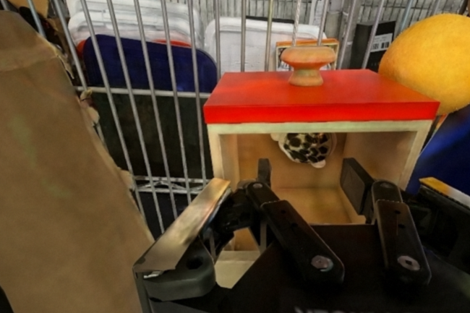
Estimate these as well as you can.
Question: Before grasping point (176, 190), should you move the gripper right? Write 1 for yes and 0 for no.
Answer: 0

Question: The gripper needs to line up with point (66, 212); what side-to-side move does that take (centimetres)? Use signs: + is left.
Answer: 19.7

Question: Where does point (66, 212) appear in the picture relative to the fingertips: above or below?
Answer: below

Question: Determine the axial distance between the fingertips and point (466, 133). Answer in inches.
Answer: 1.1

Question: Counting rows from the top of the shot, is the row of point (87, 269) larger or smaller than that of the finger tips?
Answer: larger

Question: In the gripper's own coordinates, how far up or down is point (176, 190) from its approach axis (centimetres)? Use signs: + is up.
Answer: -6.8

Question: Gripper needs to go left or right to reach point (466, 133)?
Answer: right

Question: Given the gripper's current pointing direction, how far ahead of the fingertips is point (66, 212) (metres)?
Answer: 0.012

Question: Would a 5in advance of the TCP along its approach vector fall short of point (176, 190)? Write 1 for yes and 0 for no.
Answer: 0

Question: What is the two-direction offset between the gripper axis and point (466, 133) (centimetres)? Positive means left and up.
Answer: -13.0, 1.9

